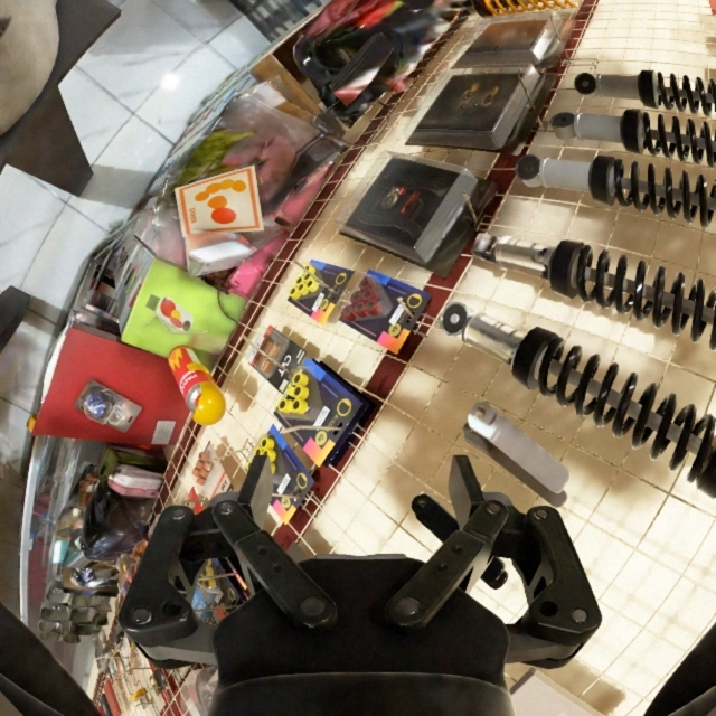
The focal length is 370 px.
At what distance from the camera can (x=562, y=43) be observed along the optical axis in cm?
36.5

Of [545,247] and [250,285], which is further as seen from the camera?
[250,285]

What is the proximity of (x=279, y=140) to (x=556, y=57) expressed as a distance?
49.8cm

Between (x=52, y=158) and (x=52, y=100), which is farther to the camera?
(x=52, y=158)

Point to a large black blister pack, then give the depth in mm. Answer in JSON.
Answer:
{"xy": [401, 214], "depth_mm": 467}

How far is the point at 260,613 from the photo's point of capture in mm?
84

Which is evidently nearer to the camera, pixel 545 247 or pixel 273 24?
pixel 545 247

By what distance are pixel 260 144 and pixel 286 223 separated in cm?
18.3

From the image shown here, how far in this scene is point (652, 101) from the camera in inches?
10.36

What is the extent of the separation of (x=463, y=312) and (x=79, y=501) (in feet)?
3.03

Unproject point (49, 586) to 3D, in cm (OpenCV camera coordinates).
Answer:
(-90.4, 67.1, 65.3)

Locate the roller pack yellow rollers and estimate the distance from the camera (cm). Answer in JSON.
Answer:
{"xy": [316, 406], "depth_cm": 42.5}

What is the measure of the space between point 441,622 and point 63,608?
4.522ft

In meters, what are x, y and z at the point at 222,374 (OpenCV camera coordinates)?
(-0.270, 0.032, 0.696)

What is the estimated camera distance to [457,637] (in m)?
0.08

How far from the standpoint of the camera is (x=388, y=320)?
0.43 m

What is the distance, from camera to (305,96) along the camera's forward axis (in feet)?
1.80

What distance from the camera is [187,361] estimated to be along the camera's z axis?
588 millimetres

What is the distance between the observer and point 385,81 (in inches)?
22.65
